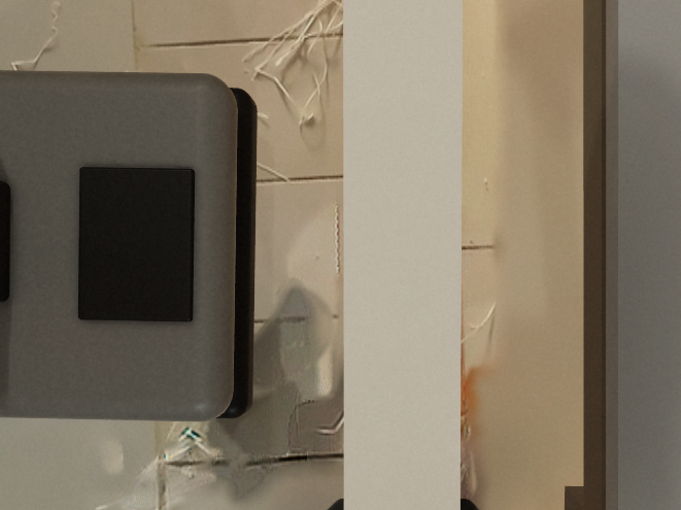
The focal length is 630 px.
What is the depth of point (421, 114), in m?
0.087
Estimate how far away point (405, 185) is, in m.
0.087
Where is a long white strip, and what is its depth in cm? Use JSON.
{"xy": [409, 184], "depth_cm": 8.7}
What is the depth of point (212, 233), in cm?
82.9
